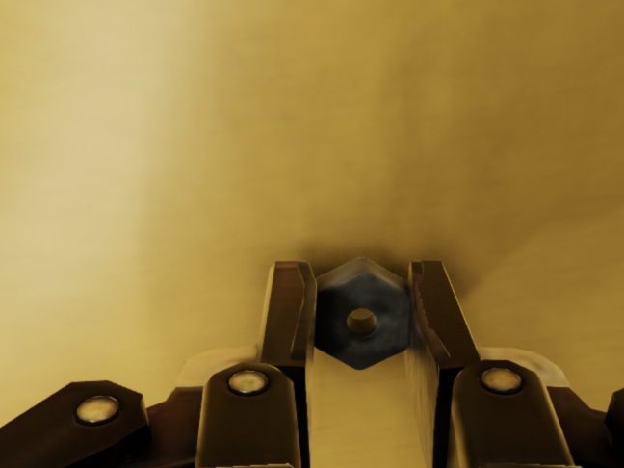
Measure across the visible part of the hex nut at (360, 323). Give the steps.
Real size: about 2.1 cm
Edges: (360, 369), (362, 257)
Size in pixels = sqrt((362 - 360)^2 + (369 - 257)^2) = 112 px
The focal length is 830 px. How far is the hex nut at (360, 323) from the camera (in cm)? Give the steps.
Depth = focal length * real size / size in pixels = 830 * 2.1 / 112 = 15.6 cm
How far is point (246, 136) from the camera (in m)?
0.155
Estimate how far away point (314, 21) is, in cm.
14.8
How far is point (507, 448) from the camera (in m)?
0.094
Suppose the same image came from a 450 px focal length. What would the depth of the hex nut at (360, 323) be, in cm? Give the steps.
Depth = focal length * real size / size in pixels = 450 * 2.1 / 112 = 8.4 cm
